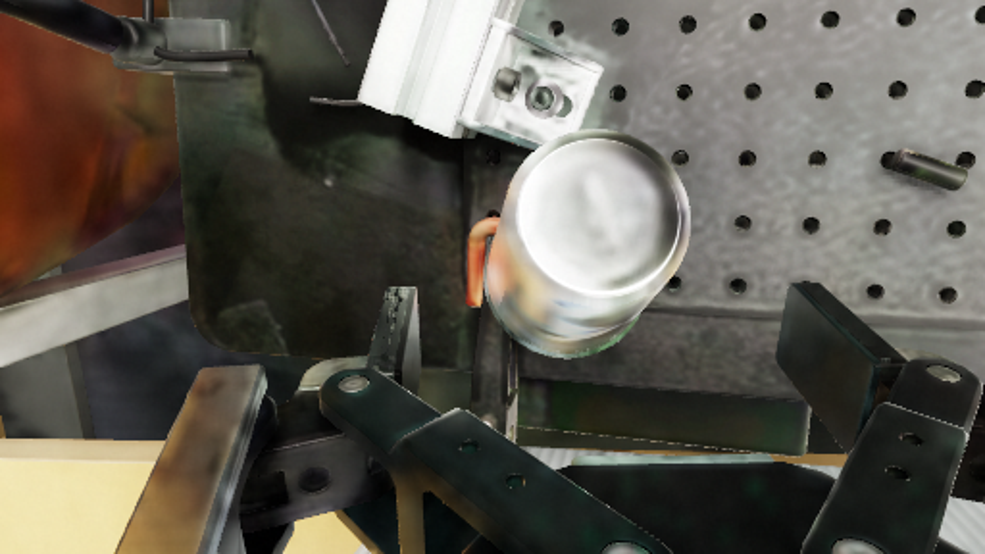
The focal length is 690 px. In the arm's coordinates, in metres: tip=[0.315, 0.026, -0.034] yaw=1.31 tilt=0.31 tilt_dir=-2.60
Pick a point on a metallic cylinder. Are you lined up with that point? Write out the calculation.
Metallic cylinder: at (587, 247)
Where the gripper would land: (595, 289)
Offset right in the picture ≈ -0.003 m
Offset up in the picture ≈ 0.011 m
Picture right, in the arm's axes = (cos(yaw), sin(yaw)) = (cos(1.31), sin(1.31)) = (0.258, 0.966)
Picture up, in the arm's axes = (-sin(yaw), cos(yaw)) = (-0.966, 0.258)
Move = offset right × picture right + offset up × picture up = -0.003 × (0.258, 0.966) + 0.011 × (-0.966, 0.258) = (-0.011, 0.000) m
Target = tip + move = (0.315, 0.026) + (-0.011, 0.000) = (0.304, 0.026) m
Distance to move = √((-0.011)² + 0.000²) = 0.011 m
Lined up (within 0.02 m)? 0.011 < 0.02, so yes
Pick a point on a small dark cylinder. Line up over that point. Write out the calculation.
Small dark cylinder: at (928, 166)
Where the gripper would land: (595, 289)
Offset right in the picture ≈ 0.113 m
Offset up in the picture ≈ 0.028 m
Picture right, in the arm's axes = (cos(yaw), sin(yaw)) = (cos(1.31), sin(1.31)) = (0.258, 0.966)
Picture up, in the arm's axes = (-sin(yaw), cos(yaw)) = (-0.966, 0.258)
Move = offset right × picture right + offset up × picture up = 0.113 × (0.258, 0.966) + 0.028 × (-0.966, 0.258) = (0.002, 0.116) m
Target = tip + move = (0.315, 0.026) + (0.002, 0.116) = (0.317, 0.142) m
Distance to move = √(0.002² + 0.116²) = 0.116 m
Lined up already (within 0.02 m)? 0.116 ≥ 0.02, so no
